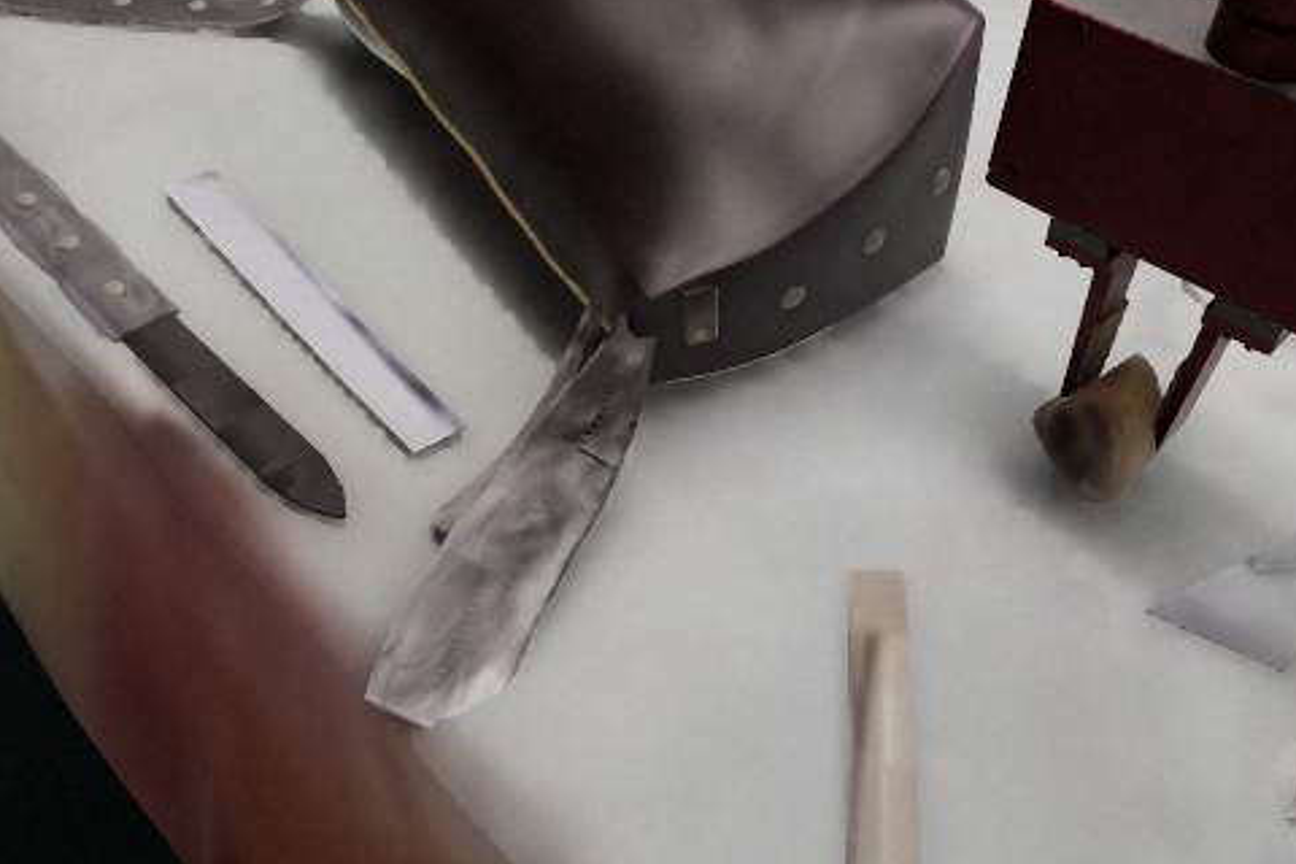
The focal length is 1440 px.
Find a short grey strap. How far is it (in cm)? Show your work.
Pixel: (484, 643)
Opposite edges: (415, 723), (626, 321)
Span in pixels = √((626 - 415)² + (723 - 321)²) = 454 px
Actual span ≈ 16.7 cm
Depth = focal length × actual span / span in pixels = 1440 × 16.7 / 454 = 53.0 cm
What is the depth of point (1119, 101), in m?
0.466
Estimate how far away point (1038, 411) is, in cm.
55.5
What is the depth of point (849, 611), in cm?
50.3
